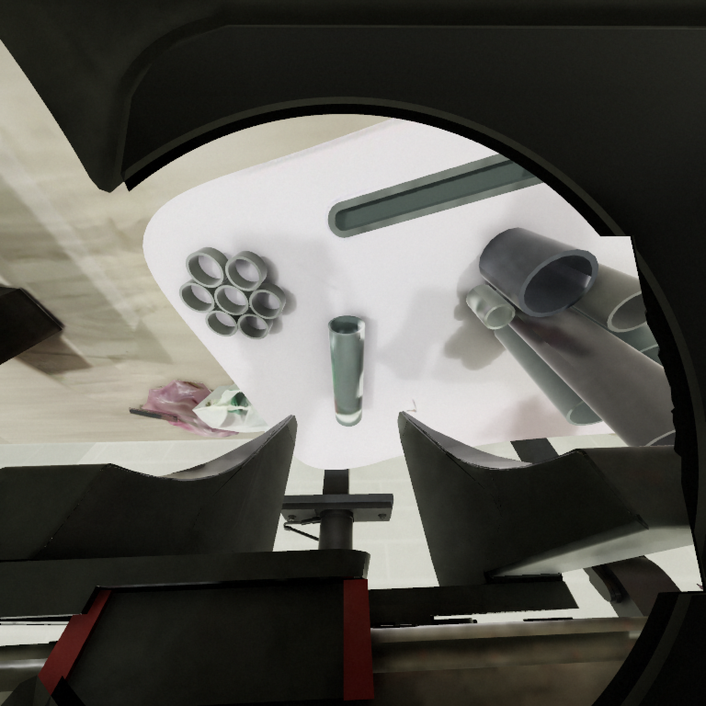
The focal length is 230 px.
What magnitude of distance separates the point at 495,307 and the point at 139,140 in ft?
0.639

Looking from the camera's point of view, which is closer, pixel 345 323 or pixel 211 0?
pixel 211 0

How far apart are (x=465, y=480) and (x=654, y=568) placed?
56.6 centimetres

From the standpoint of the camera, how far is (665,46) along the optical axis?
0.043ft

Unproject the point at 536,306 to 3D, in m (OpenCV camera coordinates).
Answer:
(0.120, -0.030, 0.154)

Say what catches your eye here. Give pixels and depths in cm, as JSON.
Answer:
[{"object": "short thick grey pipe", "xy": [545, 278], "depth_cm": 16.4}]

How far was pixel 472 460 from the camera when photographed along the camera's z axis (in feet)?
0.238

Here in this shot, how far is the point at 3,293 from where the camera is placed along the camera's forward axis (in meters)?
0.447

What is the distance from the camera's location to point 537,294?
6.40 inches

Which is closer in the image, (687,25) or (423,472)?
(687,25)

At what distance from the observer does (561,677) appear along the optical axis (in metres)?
0.025

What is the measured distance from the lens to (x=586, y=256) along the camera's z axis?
126 millimetres

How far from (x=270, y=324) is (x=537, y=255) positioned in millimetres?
197

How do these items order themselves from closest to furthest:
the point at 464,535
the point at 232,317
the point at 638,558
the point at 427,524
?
the point at 464,535
the point at 427,524
the point at 232,317
the point at 638,558

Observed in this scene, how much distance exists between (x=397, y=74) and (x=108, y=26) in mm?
14

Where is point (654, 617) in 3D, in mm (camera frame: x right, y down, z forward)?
(12, 10, 9)

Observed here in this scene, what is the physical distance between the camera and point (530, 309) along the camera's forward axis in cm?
15.0

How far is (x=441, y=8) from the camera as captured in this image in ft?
0.042
